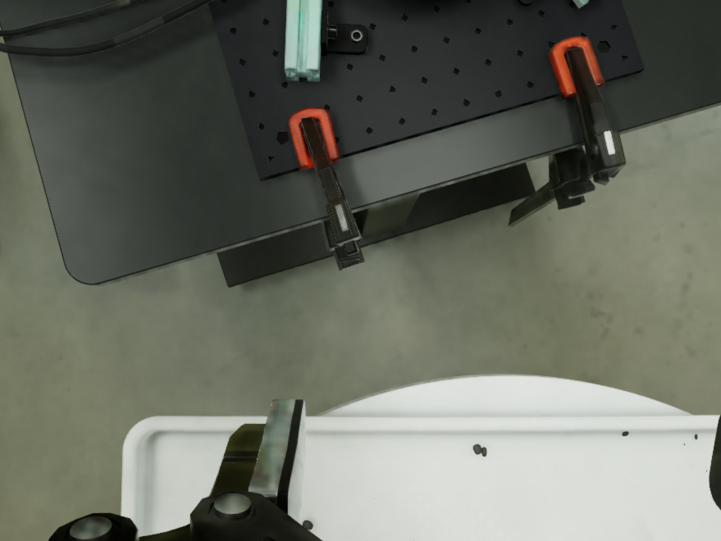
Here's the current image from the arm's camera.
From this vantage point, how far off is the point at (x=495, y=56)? ~555 mm.
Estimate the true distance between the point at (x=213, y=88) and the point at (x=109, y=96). ~78 mm.
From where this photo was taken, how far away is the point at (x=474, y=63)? ~554 mm.
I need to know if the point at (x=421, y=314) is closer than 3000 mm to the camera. Yes.
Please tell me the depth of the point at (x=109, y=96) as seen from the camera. ~554 mm.
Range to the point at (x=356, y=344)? ~1438 mm.
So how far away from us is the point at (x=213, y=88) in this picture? ~557 mm.
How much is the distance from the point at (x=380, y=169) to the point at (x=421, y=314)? ~911 mm.
